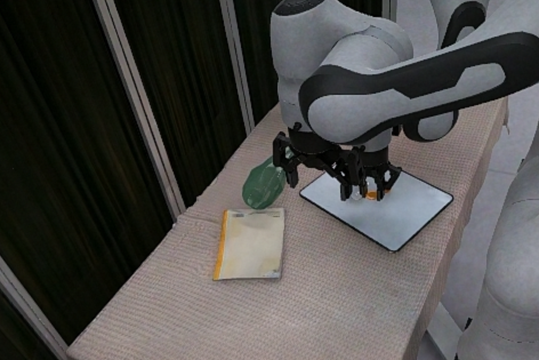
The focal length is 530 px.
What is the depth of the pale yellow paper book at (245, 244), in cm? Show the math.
True size ≈ 15.4 cm
Endpoints: (219, 244), (284, 244)
Size in the image = 284 - 219 = 65 px
Depth = focal length * true size / size in the image = 530 * 15.4 / 65 = 125.6 cm
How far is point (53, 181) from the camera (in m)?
1.177
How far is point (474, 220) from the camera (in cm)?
209.8
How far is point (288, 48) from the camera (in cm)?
65.4
